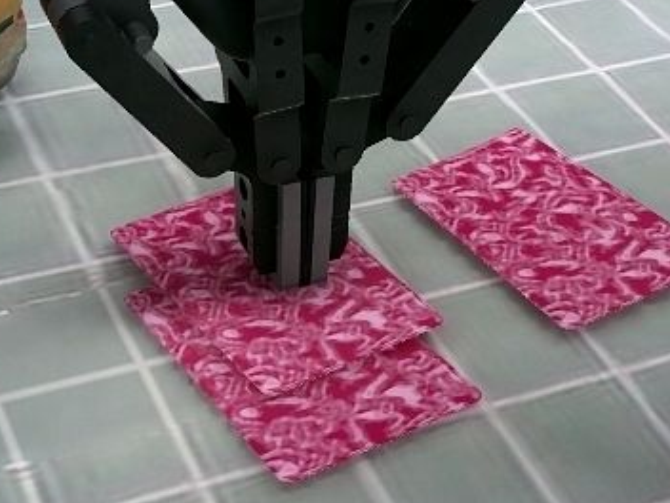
The depth of point [577, 181] exceeds that of point [366, 27] by 99 millimeters.
Along the camera's viewing axis, the playing card located at [358, 284] is 451 millimeters out.
Measured from the camera, point [526, 199] is 491 millimeters away.
